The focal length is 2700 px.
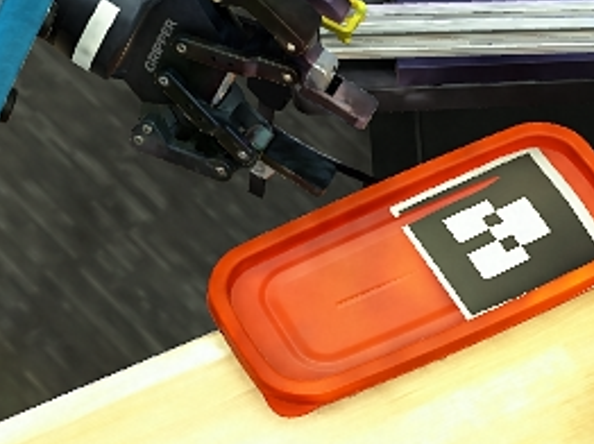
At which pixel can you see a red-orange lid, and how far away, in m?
(502, 214), 1.514 m

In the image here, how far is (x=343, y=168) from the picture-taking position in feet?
8.041

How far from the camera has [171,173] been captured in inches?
110.63

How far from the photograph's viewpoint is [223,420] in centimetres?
144.1

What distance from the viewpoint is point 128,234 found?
2764mm

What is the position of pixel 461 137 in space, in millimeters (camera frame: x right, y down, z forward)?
(156, -81, 2569)

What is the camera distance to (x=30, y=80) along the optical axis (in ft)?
9.510

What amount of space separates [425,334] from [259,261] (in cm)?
10.4

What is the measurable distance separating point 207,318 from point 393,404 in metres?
1.259

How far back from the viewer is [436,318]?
1474 mm

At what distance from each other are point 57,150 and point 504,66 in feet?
3.559

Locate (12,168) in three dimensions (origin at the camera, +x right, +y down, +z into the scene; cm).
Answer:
(-29.4, -5.5, 282.5)

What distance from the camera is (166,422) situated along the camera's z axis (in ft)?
4.731

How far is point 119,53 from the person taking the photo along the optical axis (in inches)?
54.35
